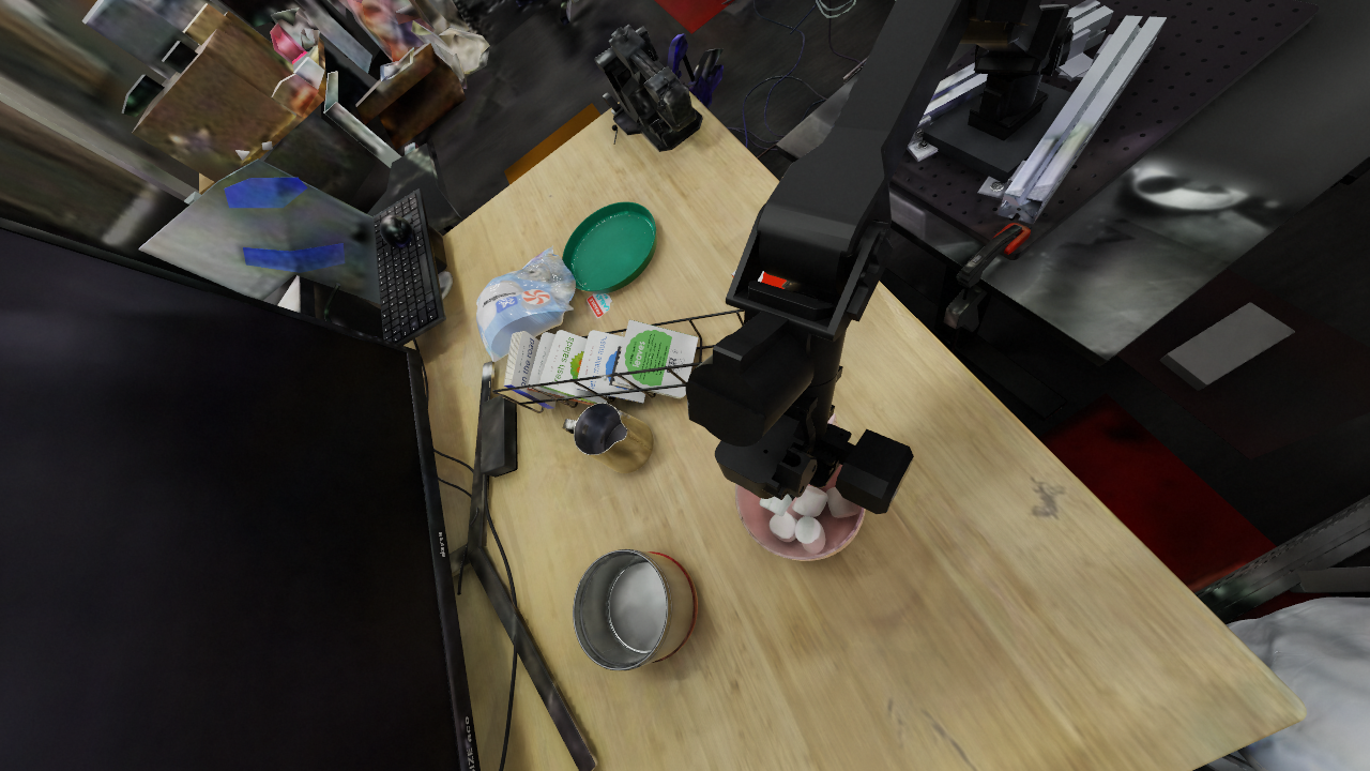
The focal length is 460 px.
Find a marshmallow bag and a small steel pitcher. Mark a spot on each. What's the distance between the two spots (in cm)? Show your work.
Marshmallow bag: at (544, 308), depth ≈ 70.7 cm
Small steel pitcher: at (629, 452), depth ≈ 58.6 cm
Offset in the image plane ≈ 25.2 cm
Depth offset = 70.7 − 58.6 = 12.1 cm
Distance = √(offset in the image plane² + depth offset²) = √(25.2² + 12.1²) = 28.0 cm
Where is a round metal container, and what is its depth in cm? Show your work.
Pixel: (627, 617)
Edge pixels: (572, 610), (697, 610)
Size in the image = 697 − 572 = 125 px
True size ≈ 13.7 cm
Depth = focal length × true size ÷ size in the image = 460 × 13.7 ÷ 125 = 50.4 cm
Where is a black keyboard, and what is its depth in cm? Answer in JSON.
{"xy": [414, 265], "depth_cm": 90.3}
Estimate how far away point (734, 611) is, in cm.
51.2
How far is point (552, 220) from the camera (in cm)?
90.5
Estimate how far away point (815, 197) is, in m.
0.27
